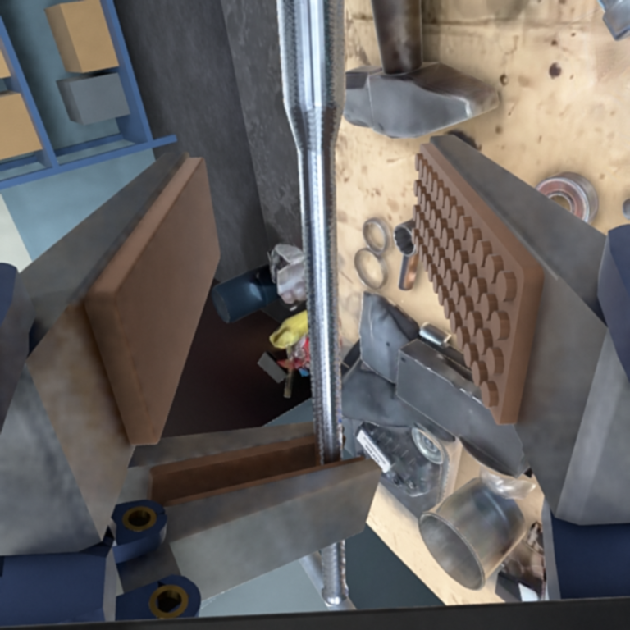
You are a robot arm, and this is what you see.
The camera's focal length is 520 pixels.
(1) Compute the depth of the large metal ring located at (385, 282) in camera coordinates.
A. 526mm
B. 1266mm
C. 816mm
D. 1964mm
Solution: A.
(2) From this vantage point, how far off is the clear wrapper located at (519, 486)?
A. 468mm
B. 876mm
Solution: A.
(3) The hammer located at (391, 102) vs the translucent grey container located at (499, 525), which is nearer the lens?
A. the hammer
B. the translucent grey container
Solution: A.
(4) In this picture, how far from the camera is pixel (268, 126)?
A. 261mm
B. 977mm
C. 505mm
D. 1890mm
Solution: D.
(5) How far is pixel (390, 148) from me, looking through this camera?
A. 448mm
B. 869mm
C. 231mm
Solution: A.
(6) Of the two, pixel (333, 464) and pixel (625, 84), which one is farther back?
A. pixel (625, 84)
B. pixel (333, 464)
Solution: A.
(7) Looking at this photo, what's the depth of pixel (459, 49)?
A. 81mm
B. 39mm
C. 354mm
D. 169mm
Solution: C.
